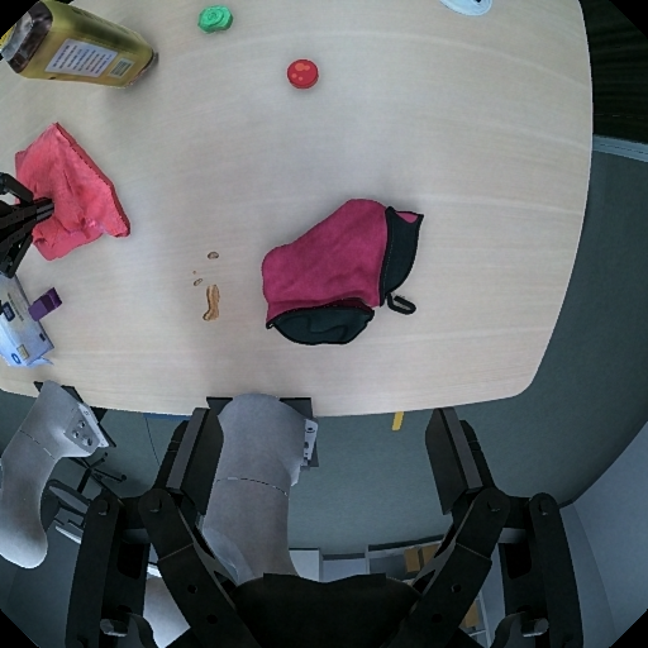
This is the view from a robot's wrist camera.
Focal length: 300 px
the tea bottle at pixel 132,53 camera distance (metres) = 0.151
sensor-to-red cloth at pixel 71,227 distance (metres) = 0.263
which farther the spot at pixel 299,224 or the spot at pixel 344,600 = spot at pixel 299,224
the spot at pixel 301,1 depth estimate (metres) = 0.168
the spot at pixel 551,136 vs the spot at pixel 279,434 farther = spot at pixel 279,434
